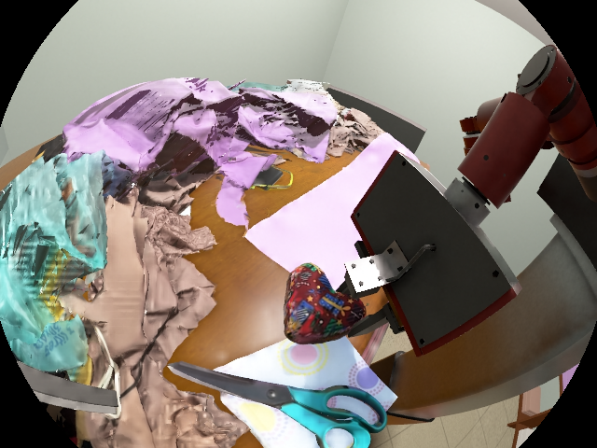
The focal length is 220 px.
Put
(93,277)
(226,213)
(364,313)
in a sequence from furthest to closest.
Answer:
(226,213)
(364,313)
(93,277)

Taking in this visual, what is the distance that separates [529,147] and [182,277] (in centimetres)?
34.2

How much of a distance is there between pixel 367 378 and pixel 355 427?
0.065 m

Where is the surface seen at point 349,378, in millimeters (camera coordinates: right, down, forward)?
(55, 168, 189)

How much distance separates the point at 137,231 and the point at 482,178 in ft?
0.964

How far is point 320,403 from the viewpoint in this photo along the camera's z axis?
0.152 m

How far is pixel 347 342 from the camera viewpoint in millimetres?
223

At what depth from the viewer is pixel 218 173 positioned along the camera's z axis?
0.420 m

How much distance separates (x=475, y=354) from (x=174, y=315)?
408 millimetres

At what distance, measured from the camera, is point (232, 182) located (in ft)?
1.286

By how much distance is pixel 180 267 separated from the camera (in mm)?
248

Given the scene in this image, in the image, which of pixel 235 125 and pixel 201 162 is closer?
pixel 201 162

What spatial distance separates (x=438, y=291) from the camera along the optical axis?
11.7 centimetres

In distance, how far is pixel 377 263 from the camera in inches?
6.36

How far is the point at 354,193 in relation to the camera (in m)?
0.503

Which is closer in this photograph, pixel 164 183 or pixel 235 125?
pixel 164 183

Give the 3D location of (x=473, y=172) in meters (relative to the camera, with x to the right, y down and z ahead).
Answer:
(0.112, -0.033, 0.104)
